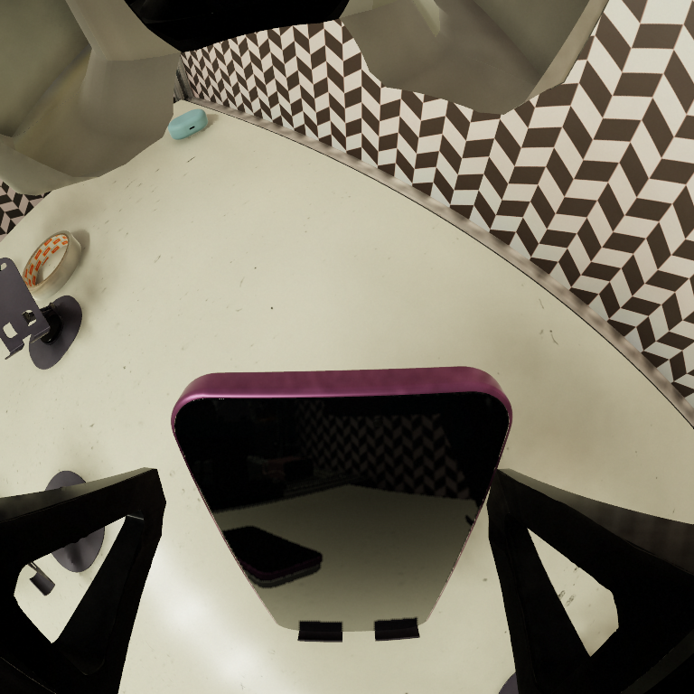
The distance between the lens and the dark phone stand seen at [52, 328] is 0.27 m.
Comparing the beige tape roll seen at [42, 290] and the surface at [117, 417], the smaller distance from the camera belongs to the surface at [117, 417].
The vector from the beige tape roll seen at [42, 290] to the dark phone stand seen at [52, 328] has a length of 0.06 m.
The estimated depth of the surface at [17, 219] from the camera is 0.42 m.
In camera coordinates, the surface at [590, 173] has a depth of 0.20 m.
